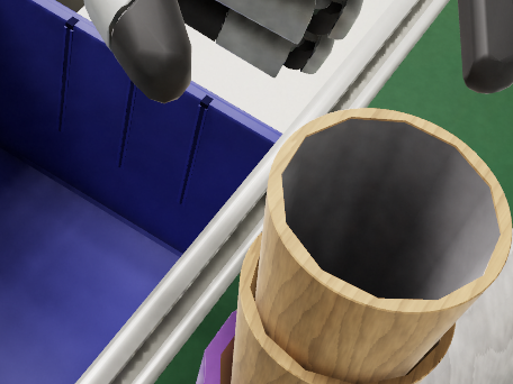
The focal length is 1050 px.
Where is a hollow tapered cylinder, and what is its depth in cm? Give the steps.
Position in the image: (343, 308)
Opposite edges: (276, 154), (454, 322)
Size in the image = √((454 - 276)² + (322 - 154)²) = 245 px
Actual size ≈ 5.0 cm
Distance from the camera = focal length · actual size / size in the image = 1050 · 5.0 / 245 = 21.4 cm
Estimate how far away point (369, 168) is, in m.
0.239
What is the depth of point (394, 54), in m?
0.494
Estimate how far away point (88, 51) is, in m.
0.550
